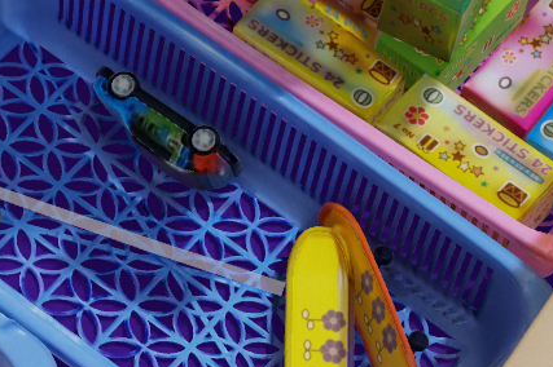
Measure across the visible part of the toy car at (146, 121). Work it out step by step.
Real size: about 6.3 cm
Edge pixels: (93, 86), (231, 178)
Size in pixels = sqrt((231 - 93)^2 + (178 - 86)^2) = 166 px
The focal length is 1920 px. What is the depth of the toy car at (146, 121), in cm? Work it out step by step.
Depth = focal length * real size / size in pixels = 1920 * 6.3 / 166 = 72.9 cm
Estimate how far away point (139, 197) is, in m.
0.74
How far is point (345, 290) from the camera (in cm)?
71.8
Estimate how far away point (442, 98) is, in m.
0.74
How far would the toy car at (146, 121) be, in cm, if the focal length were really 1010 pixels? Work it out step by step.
Depth = focal length * real size / size in pixels = 1010 * 6.3 / 166 = 38.3 cm
